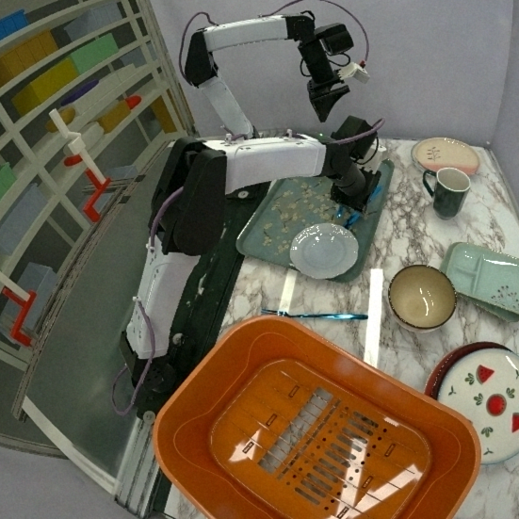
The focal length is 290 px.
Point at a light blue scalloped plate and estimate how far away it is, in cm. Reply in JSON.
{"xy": [332, 243], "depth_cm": 63.3}
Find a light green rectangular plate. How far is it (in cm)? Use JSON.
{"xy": [518, 283], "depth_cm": 44.3}
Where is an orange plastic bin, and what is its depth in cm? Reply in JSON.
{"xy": [242, 364], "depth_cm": 43.8}
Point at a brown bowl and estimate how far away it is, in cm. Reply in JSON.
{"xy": [415, 287], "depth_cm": 51.8}
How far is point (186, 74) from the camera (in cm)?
54.7
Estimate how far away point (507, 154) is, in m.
0.644
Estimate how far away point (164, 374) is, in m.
0.462
